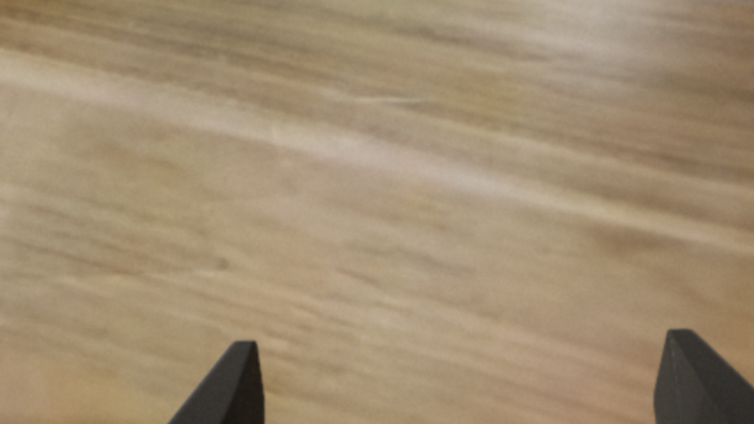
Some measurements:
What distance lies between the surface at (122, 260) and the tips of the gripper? It's 17.8 centimetres.
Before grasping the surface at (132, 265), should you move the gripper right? no
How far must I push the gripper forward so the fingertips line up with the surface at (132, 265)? 12.4 centimetres along the approach axis.
